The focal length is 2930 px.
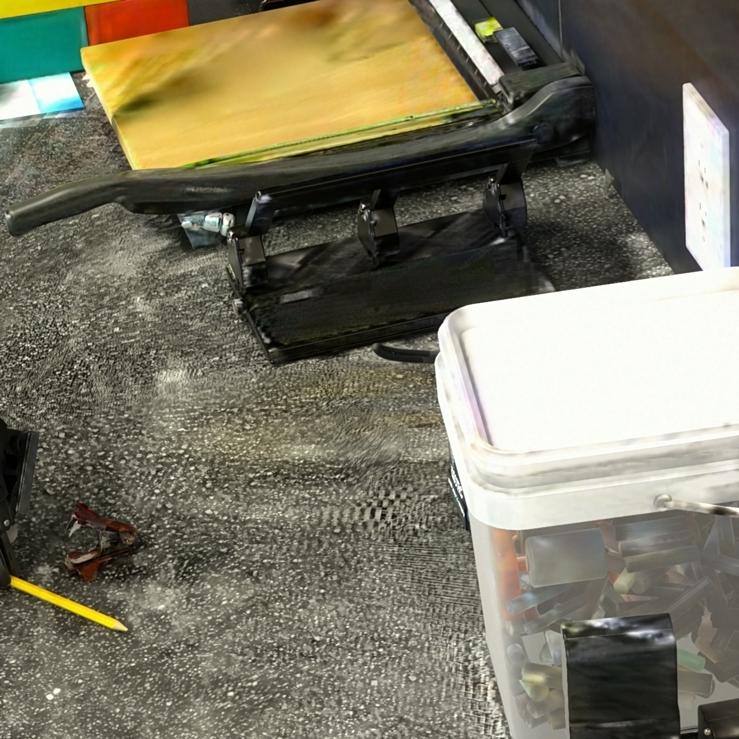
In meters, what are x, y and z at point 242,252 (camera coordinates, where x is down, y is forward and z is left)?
(-0.096, 2.401, 0.104)

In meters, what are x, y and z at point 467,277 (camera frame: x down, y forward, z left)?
(-0.076, 2.418, -0.081)

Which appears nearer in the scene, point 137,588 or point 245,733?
point 245,733

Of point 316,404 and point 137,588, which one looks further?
point 316,404

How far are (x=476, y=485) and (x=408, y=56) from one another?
948 millimetres

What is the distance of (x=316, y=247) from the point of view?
2.481m

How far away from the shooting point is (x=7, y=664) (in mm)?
2066

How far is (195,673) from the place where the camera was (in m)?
2.040

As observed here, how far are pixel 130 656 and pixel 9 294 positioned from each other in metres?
0.523

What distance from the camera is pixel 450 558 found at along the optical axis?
212.8 cm

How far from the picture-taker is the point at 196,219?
2.504m

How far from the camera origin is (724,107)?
2.209 meters

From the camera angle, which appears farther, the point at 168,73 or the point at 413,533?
the point at 168,73

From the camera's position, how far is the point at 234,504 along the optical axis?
2206 mm

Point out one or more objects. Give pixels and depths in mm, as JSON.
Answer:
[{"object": "pencil", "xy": [42, 593], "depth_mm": 2121}, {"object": "dark red staple remover", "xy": [87, 564], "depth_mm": 2147}]

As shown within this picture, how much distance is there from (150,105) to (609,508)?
0.961 metres

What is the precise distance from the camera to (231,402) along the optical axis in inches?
91.48

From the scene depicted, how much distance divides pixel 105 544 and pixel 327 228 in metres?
0.489
